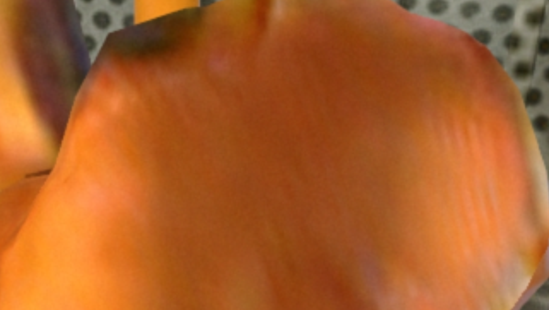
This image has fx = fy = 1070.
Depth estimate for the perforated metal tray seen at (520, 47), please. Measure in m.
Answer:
approximately 0.347 meters
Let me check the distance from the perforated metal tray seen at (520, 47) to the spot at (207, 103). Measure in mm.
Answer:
approximately 293 millimeters
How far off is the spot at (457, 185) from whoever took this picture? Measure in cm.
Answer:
approximately 7.8 centimeters
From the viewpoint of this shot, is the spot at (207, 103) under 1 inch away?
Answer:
no
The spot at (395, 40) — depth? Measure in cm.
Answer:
approximately 7.3 centimeters
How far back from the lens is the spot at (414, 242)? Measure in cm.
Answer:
approximately 8.0 centimeters
